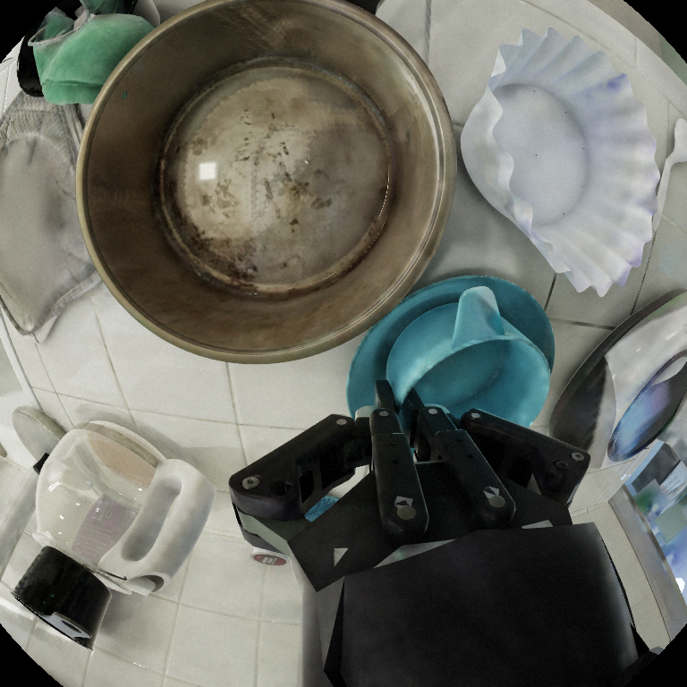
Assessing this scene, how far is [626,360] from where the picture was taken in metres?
0.170

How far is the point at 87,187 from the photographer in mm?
90

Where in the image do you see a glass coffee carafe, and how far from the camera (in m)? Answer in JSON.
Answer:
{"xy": [132, 498], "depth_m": 0.184}

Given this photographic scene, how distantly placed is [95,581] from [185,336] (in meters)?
0.214

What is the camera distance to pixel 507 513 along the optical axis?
0.062 metres

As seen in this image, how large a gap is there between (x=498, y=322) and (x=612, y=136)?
14.8 centimetres

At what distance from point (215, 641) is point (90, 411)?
30.8 centimetres

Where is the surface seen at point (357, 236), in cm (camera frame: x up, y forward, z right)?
(5.9, 16.1, 0.8)

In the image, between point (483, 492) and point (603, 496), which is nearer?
point (483, 492)

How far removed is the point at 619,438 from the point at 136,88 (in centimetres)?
42.2

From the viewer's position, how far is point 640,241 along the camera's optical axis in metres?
0.103

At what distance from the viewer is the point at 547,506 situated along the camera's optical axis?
0.069 m

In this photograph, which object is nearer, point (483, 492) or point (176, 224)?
point (483, 492)

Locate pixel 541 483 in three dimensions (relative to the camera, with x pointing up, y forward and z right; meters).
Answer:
(-0.049, 0.083, 0.069)

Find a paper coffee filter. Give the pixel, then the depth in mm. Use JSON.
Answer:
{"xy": [530, 95], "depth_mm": 112}

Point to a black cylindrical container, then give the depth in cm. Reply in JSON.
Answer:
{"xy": [103, 590], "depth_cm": 12.5}

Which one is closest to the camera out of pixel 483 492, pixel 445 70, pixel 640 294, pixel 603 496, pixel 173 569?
pixel 483 492

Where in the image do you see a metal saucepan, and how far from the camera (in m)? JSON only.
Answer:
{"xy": [309, 221], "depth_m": 0.156}

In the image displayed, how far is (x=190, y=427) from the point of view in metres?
0.236

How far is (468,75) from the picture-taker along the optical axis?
113 millimetres

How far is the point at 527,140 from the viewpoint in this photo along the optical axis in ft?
0.417
